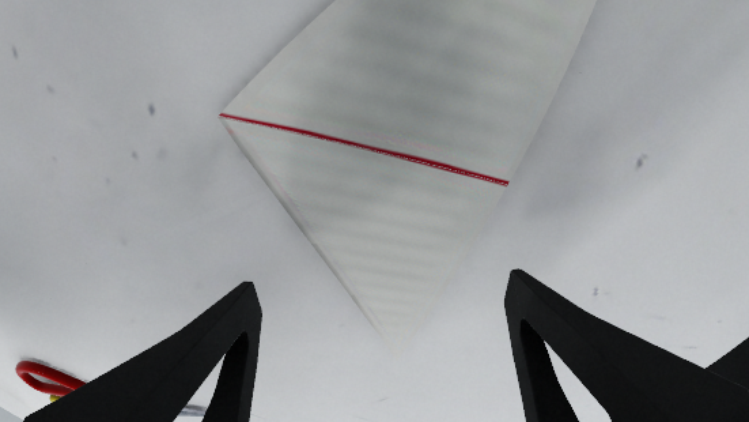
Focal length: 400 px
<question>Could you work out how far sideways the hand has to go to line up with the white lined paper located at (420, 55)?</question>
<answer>0.8cm to the right</answer>
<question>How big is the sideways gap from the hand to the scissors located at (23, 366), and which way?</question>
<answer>29.0cm to the left</answer>
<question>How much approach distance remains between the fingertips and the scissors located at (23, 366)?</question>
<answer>3.5cm</answer>
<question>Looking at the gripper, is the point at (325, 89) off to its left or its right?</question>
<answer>Left</answer>
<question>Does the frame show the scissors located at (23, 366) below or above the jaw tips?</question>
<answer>Below</answer>
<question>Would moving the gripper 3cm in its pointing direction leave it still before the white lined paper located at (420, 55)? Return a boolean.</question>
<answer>False</answer>
